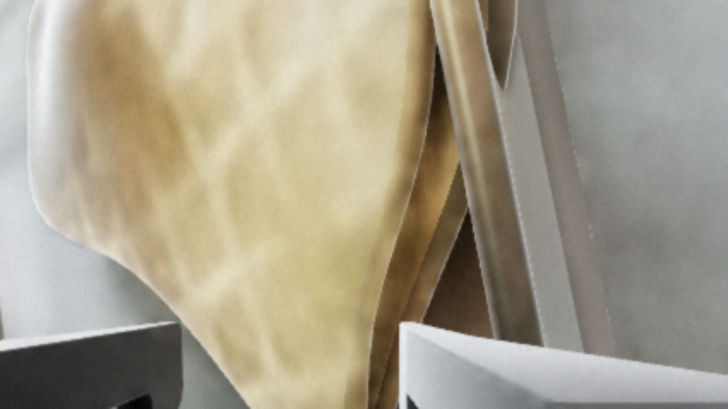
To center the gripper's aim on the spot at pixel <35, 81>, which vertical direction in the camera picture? up
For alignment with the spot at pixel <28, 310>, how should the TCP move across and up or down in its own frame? left 26 centimetres, then down 14 centimetres
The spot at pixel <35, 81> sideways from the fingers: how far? left 15 centimetres
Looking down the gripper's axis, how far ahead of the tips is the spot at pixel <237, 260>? around 6 centimetres
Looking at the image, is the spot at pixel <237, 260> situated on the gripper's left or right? left
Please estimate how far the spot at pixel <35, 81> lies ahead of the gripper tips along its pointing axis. around 19 centimetres
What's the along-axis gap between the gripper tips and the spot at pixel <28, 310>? around 34 centimetres
